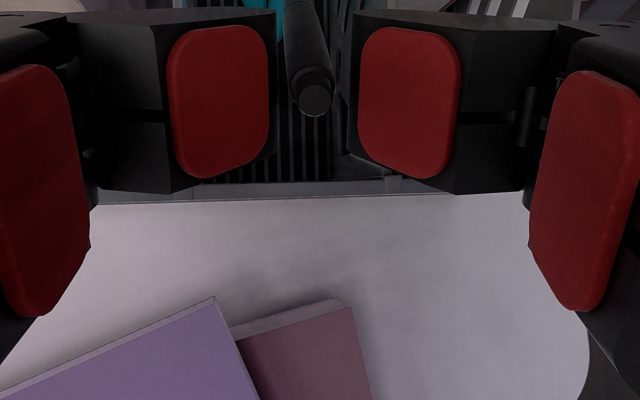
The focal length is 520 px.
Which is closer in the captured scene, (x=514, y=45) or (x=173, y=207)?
(x=514, y=45)

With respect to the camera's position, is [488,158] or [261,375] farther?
[261,375]

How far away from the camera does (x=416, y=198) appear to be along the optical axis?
0.30 metres

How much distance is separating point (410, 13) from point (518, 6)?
0.21 metres

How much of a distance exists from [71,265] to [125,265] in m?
0.20

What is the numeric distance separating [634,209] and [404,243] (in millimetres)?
240

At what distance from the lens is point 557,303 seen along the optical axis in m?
0.32

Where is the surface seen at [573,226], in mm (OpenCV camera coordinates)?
(38, 4, 78)

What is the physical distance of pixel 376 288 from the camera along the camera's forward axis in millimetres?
302

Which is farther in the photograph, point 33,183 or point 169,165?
point 169,165

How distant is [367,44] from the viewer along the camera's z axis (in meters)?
0.13

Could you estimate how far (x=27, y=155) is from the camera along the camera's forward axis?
70 mm

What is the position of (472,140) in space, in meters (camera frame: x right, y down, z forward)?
(0.035, -0.014, 0.118)

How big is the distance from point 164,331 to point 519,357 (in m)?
0.22

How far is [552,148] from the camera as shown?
87mm

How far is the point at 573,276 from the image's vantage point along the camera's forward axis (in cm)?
7.7

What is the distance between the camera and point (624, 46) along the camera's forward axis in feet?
0.26
